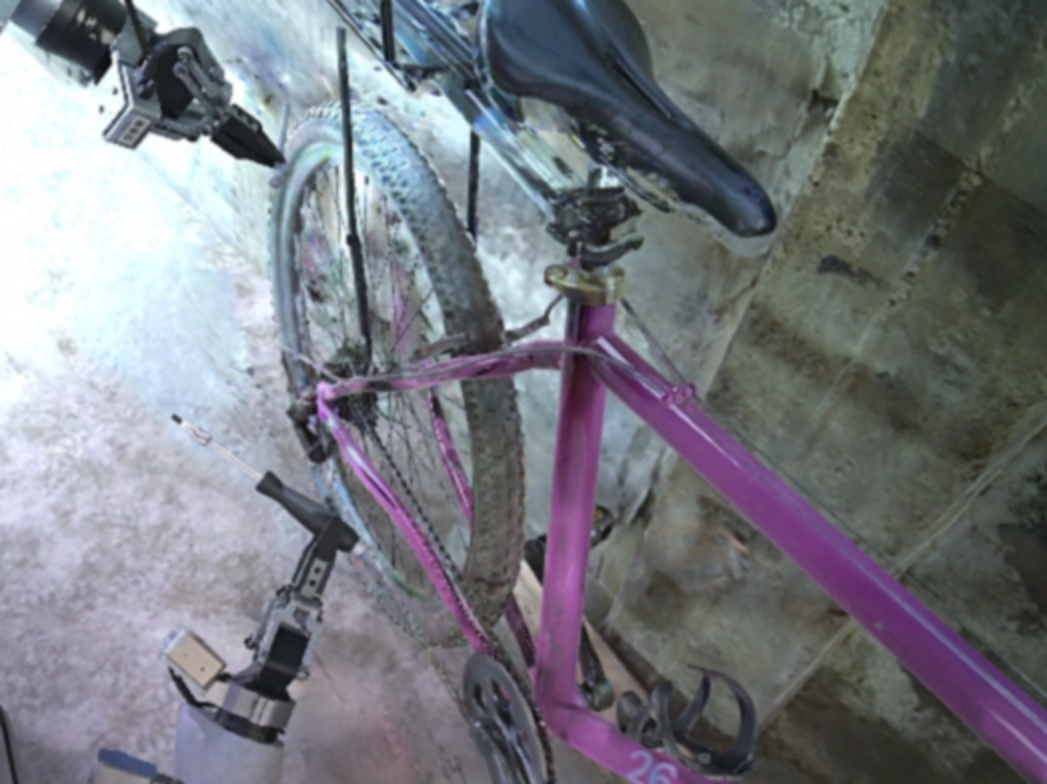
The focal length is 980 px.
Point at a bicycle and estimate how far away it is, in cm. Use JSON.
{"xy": [599, 85], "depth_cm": 61.8}
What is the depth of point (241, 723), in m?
0.703
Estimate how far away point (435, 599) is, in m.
1.121
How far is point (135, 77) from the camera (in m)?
0.684
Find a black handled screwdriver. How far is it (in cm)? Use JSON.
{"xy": [313, 517], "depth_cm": 74.3}
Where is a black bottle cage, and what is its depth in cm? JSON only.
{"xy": [633, 727], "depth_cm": 72.9}
